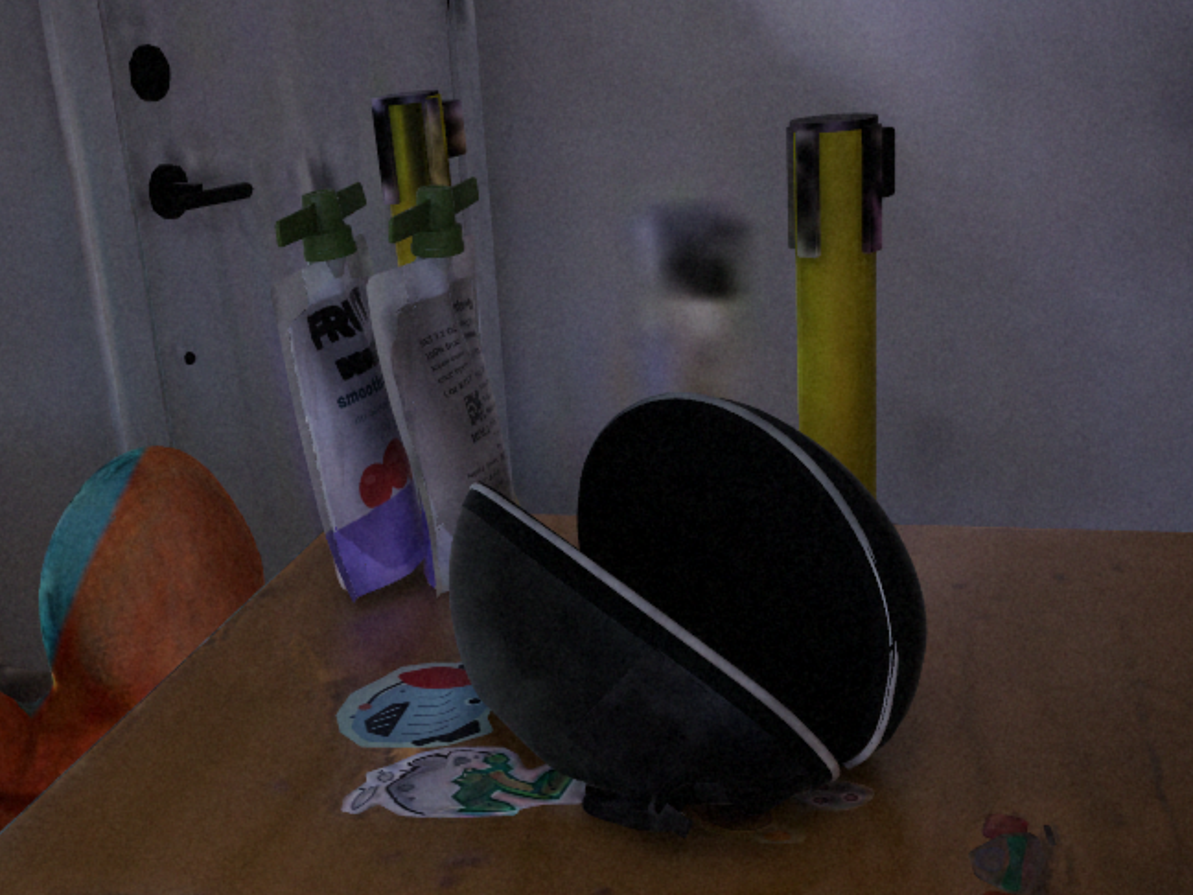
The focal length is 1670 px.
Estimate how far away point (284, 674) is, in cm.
51.5
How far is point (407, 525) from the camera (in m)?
0.575
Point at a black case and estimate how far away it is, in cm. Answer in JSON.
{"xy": [812, 643], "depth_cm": 46.6}
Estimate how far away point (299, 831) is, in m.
0.426
